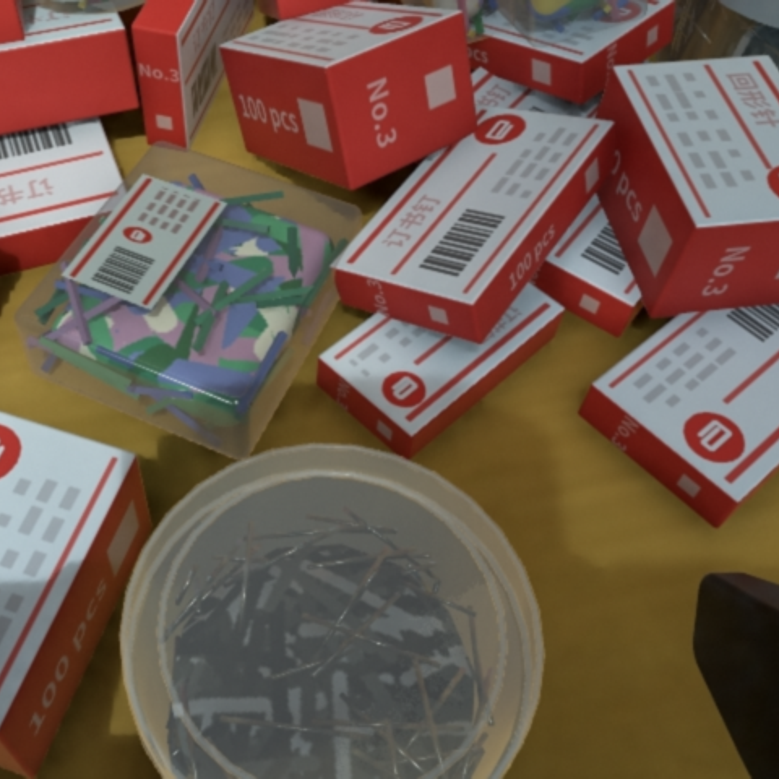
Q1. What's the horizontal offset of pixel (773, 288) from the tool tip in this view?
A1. Should be 10.4 centimeters to the right.

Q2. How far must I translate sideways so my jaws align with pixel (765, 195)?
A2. I'd say 9.5 centimeters to the right.

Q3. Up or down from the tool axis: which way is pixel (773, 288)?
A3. Move up.

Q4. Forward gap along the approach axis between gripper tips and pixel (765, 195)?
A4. About 10.2 centimeters.

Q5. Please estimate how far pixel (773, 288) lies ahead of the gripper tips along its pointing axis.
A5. That'd be 11.1 centimeters.

